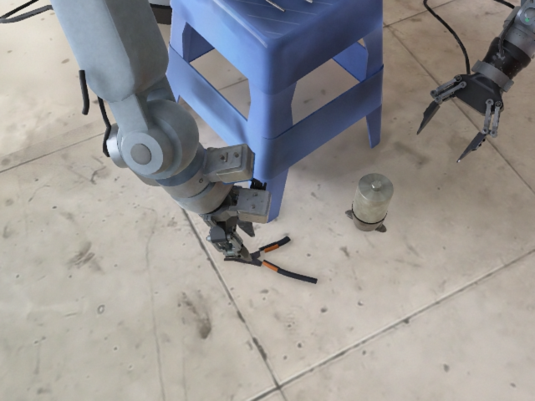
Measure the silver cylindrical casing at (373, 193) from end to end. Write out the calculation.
Actual size ≈ 8.6 cm
Endpoints: (364, 222), (380, 174)
Apparent size = √((380 - 364)² + (222 - 174)²) = 51 px
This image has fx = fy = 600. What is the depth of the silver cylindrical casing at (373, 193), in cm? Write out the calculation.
Distance = focal length · actual size / apparent size = 600 · 8.6 / 51 = 101.2 cm
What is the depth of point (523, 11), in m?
0.910
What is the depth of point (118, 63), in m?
0.650
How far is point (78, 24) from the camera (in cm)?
64.2
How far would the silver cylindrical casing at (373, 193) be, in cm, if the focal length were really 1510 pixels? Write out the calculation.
Distance = focal length · actual size / apparent size = 1510 · 8.6 / 51 = 254.6 cm
